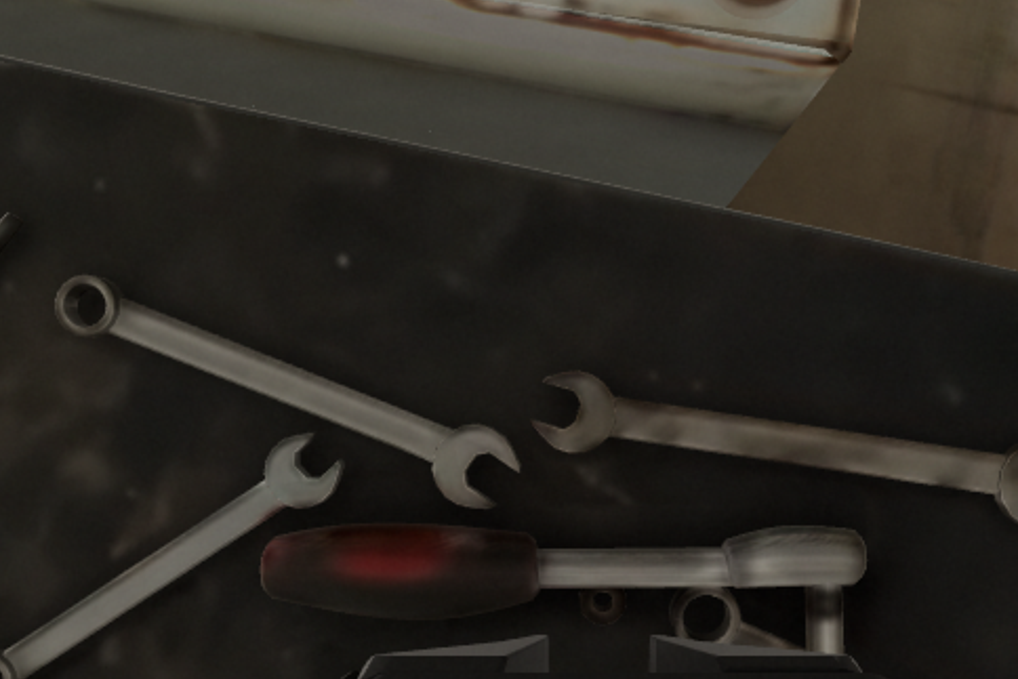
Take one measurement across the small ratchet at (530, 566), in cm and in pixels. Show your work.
Actual size: about 13.5 cm
Endpoints: (267, 546), (841, 590)
Size in the image = sqrt((841 - 267)^2 + (590 - 546)^2) = 576 px
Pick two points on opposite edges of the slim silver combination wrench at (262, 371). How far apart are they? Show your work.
Actual size: about 11.0 cm
Endpoints: (65, 283), (470, 464)
Size in the image = sqrt((470 - 65)^2 + (464 - 283)^2) = 444 px
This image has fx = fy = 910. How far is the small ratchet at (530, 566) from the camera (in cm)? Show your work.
Distance from the camera = focal length * actual size / size in the image = 910 * 13.5 / 576 = 21.3 cm
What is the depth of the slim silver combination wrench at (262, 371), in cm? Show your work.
Distance from the camera = focal length * actual size / size in the image = 910 * 11.0 / 444 = 22.5 cm
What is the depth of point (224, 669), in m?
0.229
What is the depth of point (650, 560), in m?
0.216
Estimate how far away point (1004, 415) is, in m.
0.228
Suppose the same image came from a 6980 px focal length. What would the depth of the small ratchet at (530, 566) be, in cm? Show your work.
Distance from the camera = focal length * actual size / size in the image = 6980 * 13.5 / 576 = 163.6 cm
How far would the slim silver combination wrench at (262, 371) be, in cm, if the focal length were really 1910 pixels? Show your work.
Distance from the camera = focal length * actual size / size in the image = 1910 * 11.0 / 444 = 47.3 cm
